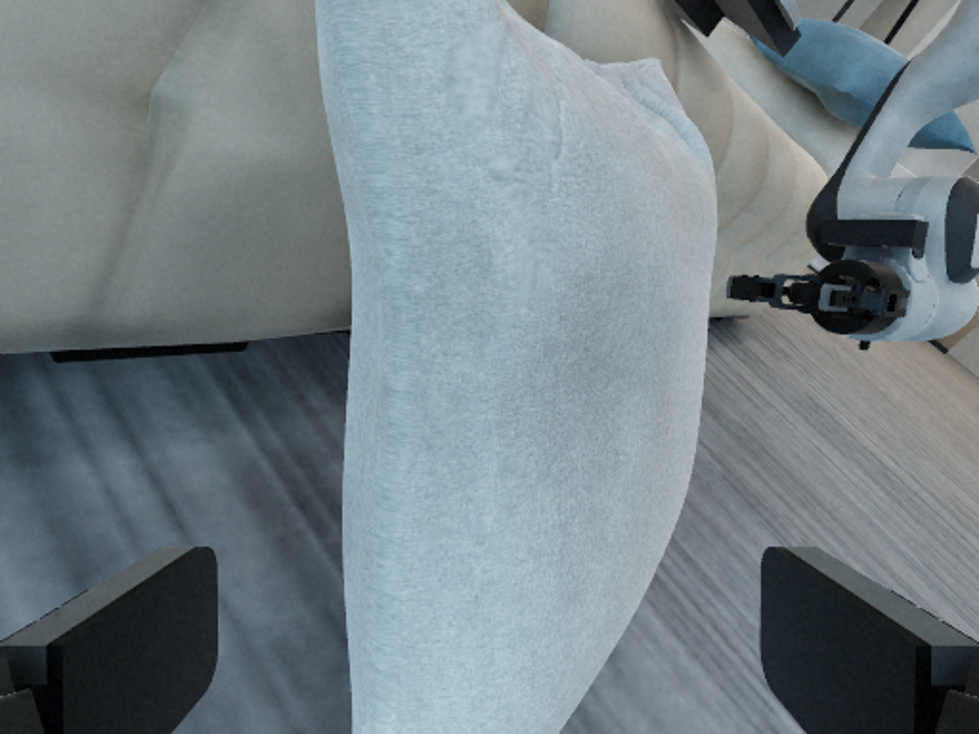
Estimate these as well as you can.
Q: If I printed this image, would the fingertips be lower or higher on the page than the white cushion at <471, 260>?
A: Lower.
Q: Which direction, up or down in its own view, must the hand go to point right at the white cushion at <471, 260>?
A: Up.
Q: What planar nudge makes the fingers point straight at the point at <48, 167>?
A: 0.187 m left; 0.118 m up.
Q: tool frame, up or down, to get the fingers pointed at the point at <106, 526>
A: Down.
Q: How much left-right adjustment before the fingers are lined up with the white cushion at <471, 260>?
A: 0.006 m left.
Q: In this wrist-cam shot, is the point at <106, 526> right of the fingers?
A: No.
